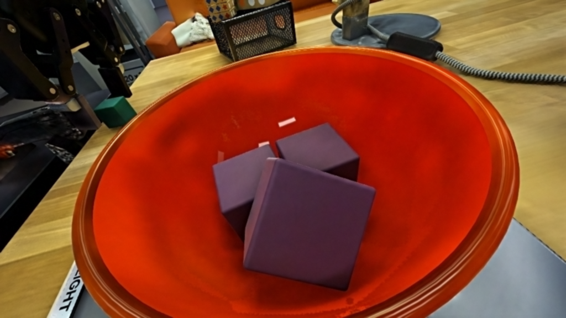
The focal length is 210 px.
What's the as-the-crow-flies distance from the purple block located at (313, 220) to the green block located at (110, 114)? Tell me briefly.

They're about 287 millimetres apart.

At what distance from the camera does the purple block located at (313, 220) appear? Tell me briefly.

The depth is 47 millimetres.

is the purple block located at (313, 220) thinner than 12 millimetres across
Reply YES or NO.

NO

